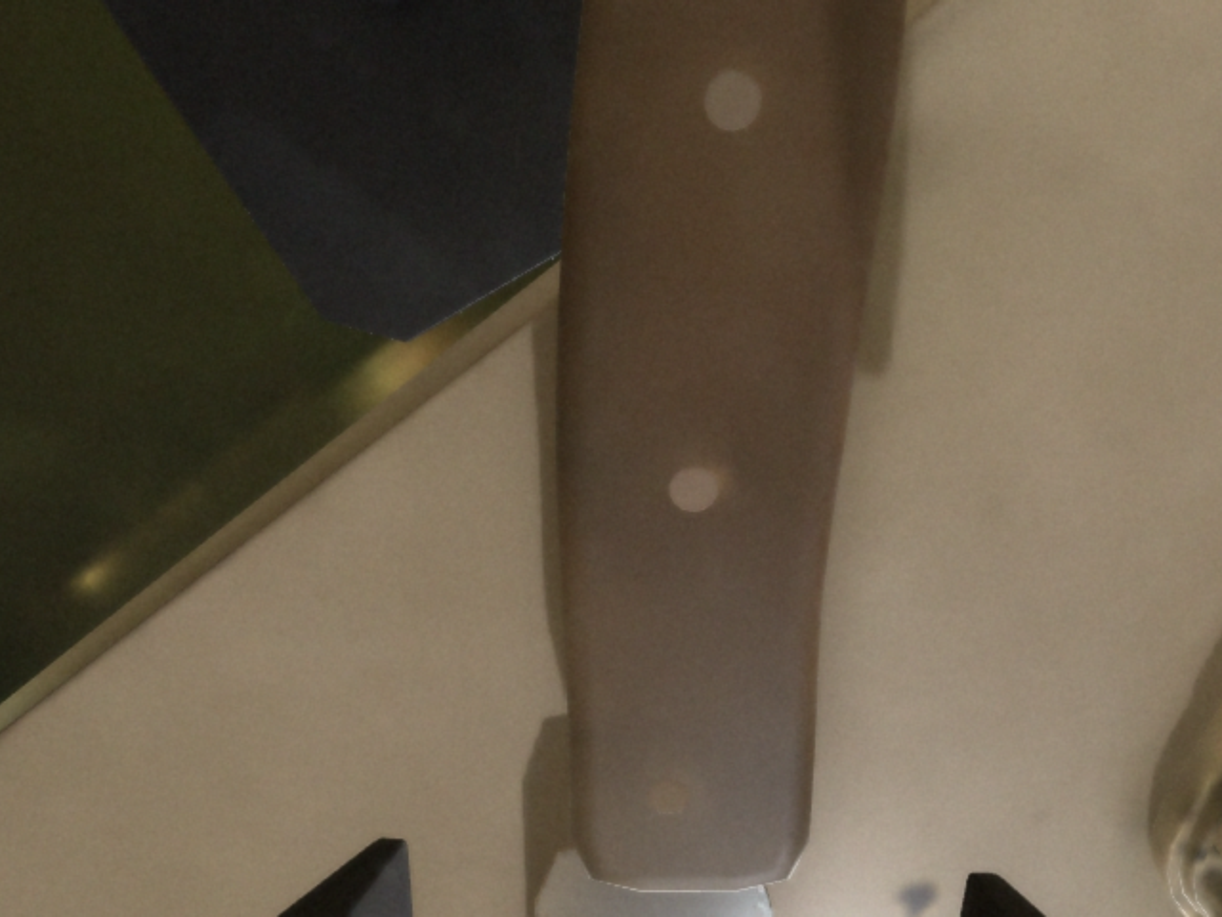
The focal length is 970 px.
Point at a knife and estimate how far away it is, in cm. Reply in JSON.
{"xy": [747, 151], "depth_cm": 8.9}
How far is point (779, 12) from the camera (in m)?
0.09
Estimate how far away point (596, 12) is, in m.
0.09
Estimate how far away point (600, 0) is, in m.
0.09
